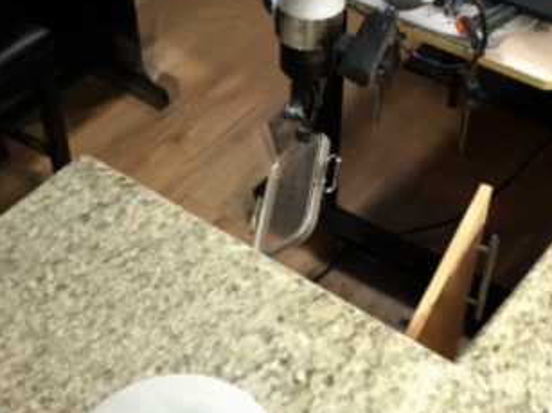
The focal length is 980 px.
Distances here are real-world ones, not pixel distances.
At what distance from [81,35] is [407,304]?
125.8cm

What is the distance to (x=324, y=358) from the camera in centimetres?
105.6

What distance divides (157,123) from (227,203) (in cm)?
37.5

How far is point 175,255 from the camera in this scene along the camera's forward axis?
1.164 metres

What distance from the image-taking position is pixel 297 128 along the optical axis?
54.33 inches

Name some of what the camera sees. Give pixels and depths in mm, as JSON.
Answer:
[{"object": "wooden cabinet door", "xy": [425, 327], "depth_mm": 1314}, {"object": "lunch box lid", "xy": [310, 176], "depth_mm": 1354}]

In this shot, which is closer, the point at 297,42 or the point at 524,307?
the point at 524,307

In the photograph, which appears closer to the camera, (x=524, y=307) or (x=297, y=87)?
(x=524, y=307)

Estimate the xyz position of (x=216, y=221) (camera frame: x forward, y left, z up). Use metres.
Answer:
(2.402, 0.146, -0.038)

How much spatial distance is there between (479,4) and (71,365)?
2.354 ft

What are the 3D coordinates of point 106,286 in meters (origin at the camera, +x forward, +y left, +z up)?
(1.130, 0.197, -0.093)

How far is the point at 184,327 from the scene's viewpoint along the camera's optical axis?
3.564ft

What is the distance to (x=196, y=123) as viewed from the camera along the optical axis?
267.1 centimetres

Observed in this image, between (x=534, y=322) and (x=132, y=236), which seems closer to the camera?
(x=534, y=322)

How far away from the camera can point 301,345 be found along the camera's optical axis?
3.505ft

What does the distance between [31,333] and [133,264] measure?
146mm

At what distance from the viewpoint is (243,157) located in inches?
101.22

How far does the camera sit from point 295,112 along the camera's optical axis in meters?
1.312
